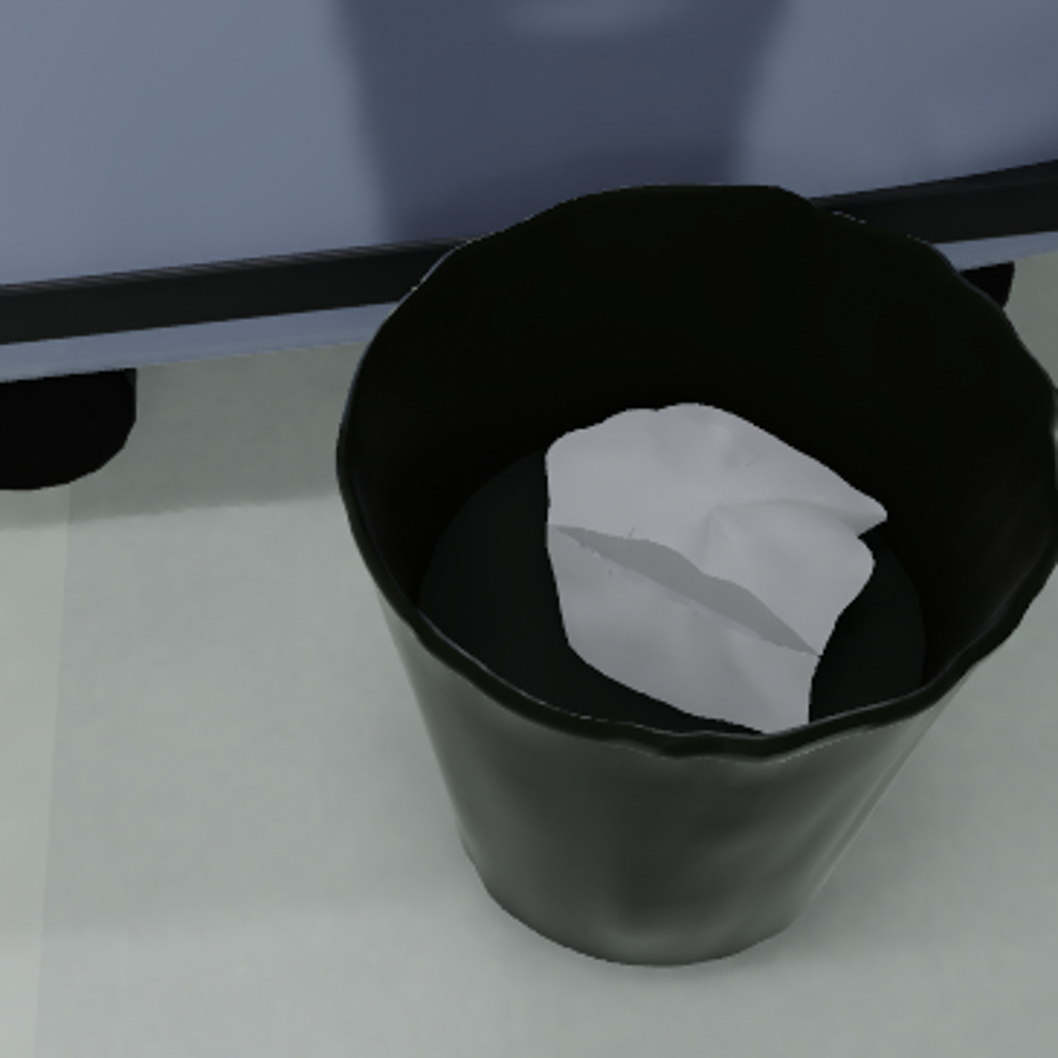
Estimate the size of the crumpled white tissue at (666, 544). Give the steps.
True size ≈ 12.5 cm
Edge pixels: (548, 495), (837, 617)
Size in the image = √((837 - 548)² + (617 - 495)²) = 314 px
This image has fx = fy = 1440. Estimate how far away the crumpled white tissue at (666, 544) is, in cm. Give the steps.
Depth = focal length × true size / size in the image = 1440 × 12.5 / 314 = 57.3 cm
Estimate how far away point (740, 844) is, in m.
0.51
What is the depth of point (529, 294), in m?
0.58
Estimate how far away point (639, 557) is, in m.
0.57
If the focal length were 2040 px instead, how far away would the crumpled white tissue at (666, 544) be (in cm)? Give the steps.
Depth = focal length × true size / size in the image = 2040 × 12.5 / 314 = 81.2 cm
